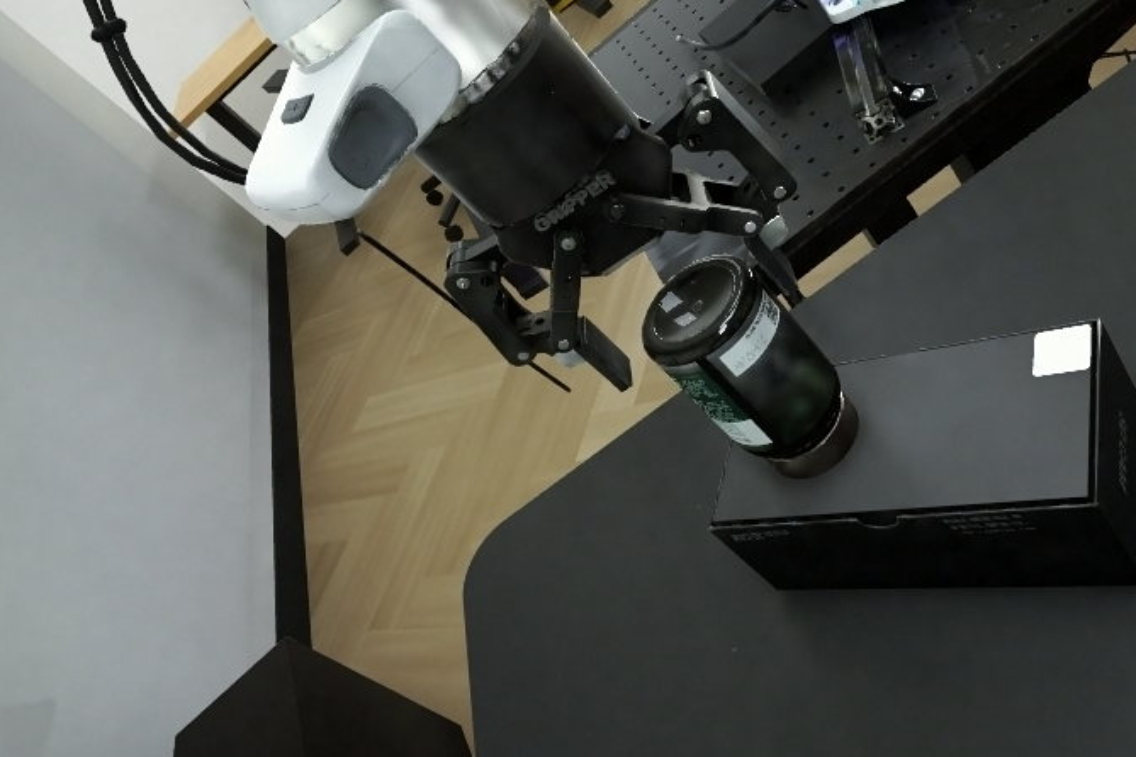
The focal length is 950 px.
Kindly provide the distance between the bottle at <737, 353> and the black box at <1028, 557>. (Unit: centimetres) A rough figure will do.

About 17cm apart.

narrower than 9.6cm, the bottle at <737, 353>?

Yes

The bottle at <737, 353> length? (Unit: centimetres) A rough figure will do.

I'd say 10cm.

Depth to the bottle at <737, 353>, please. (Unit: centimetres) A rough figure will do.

Depth: 43cm.

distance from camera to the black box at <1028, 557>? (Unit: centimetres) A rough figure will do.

Looks like 45cm.

